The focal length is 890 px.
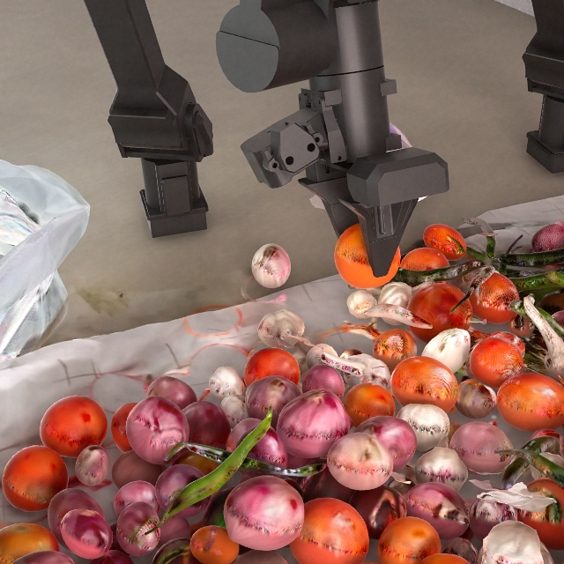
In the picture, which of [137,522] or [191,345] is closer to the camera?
[137,522]

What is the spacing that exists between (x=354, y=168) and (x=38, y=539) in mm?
319

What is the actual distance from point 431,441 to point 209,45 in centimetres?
95.9

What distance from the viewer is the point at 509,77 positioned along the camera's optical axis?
1.278m

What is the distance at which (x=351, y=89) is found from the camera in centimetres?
63.9

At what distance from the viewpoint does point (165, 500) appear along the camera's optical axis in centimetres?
56.8

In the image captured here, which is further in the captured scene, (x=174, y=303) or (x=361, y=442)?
(x=174, y=303)

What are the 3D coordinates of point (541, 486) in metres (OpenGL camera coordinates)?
(0.166, -0.130, -0.567)

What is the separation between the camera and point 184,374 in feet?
2.436

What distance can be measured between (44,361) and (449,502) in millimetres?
351

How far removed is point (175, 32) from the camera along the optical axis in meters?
1.493

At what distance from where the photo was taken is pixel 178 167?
0.895 meters

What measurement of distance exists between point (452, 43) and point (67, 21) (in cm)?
66.9

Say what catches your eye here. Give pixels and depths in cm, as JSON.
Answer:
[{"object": "tomato", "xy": [352, 268], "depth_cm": 68.9}, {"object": "onion", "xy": [263, 527], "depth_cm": 52.2}]

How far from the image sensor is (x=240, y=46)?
0.587m

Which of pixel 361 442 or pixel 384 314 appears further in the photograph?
pixel 384 314

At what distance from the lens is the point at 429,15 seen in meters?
1.526

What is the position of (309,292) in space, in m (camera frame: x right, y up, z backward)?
(0.026, -0.010, -0.837)
